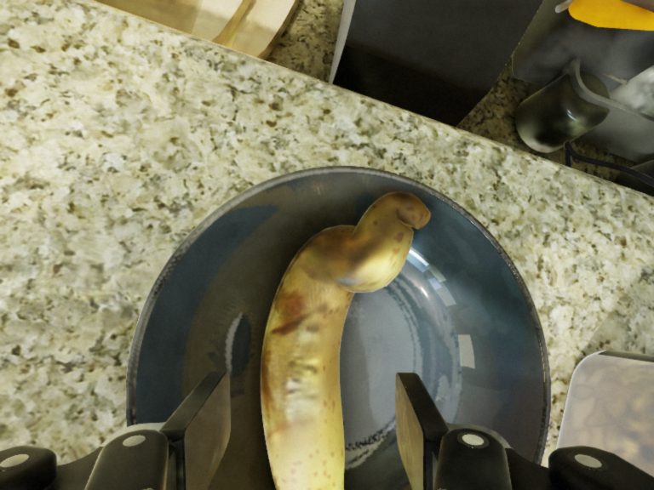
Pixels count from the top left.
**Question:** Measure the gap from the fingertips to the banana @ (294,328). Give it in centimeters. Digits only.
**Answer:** 5.9

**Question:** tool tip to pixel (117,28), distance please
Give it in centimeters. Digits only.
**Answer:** 24.7

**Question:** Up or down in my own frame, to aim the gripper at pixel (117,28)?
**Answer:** up

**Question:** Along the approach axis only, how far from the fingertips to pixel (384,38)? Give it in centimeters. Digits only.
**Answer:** 15.7

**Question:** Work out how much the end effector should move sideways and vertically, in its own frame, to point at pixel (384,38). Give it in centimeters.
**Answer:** right: 4.7, then up: 20.0

